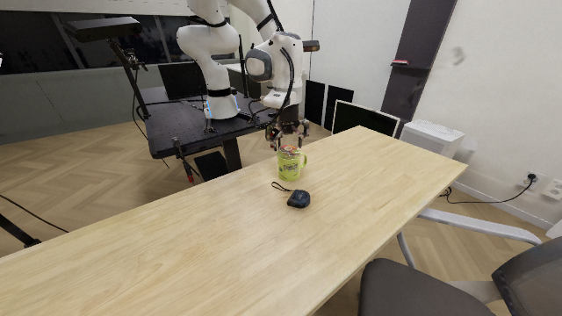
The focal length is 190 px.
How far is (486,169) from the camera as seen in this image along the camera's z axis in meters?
1.42

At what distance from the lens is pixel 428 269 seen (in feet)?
3.48

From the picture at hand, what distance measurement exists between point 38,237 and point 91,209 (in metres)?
0.29

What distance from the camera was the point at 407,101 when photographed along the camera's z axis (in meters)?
1.72

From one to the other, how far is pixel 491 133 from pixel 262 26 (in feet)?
5.77

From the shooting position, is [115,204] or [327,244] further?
[115,204]

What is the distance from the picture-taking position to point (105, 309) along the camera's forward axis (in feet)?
1.21

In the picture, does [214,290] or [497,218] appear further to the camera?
[497,218]

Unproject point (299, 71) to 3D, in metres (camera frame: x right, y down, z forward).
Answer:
(0.049, -0.234, 0.506)

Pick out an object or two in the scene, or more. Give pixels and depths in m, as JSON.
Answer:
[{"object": "dark blue tape measure", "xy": [301, 195], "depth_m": 0.576}, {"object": "green mug", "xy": [293, 173], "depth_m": 0.667}]

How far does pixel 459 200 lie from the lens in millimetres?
1494

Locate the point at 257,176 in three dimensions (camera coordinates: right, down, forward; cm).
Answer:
(-8.9, 7.2, 71.2)

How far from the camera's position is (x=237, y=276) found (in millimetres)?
414

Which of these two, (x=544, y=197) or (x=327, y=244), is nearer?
(x=327, y=244)

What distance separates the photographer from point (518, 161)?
4.169 feet

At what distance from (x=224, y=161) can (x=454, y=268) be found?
153.2 cm

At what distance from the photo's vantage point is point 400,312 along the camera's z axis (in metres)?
0.55

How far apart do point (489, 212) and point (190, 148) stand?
207.3 cm
